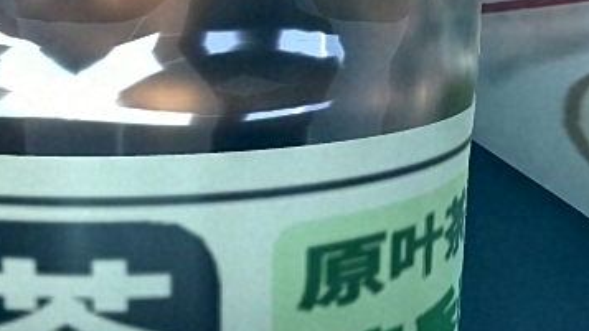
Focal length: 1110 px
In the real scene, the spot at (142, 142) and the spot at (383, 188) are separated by 2.0 cm, point to point.
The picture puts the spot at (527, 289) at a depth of 15.1 cm.
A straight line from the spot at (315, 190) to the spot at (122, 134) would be 1.5 cm long.
